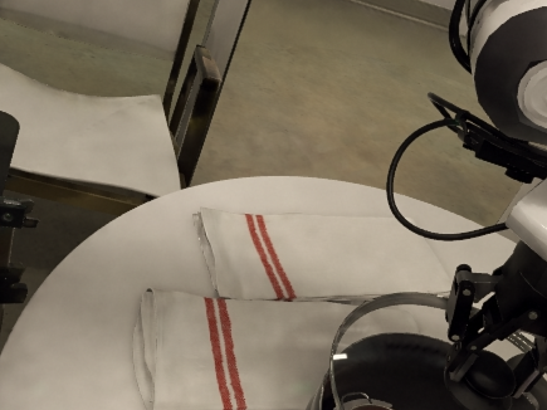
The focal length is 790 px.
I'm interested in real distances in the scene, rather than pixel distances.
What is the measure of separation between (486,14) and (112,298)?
1.692 feet

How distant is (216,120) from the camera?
2475 mm

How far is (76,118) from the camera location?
1611mm

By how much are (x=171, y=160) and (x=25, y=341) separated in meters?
0.836

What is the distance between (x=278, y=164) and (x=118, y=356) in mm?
1645

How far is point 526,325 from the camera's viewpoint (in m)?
0.584

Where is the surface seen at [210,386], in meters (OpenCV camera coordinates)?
(-0.062, 0.178, 0.781)

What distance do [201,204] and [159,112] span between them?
2.603 feet

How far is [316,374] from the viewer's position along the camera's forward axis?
84.0cm

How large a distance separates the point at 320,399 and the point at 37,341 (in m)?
0.284

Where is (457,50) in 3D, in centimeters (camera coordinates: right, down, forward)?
(12.6, -10.6, 53.9)

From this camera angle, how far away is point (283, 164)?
7.907 ft

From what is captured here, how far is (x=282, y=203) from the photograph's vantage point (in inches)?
41.89

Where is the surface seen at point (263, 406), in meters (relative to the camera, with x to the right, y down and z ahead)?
(-0.010, 0.197, 0.779)

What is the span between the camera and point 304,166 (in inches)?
95.99

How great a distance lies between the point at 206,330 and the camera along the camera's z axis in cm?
83.9

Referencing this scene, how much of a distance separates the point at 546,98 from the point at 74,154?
45.55 inches

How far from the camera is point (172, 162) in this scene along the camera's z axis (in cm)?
156.4
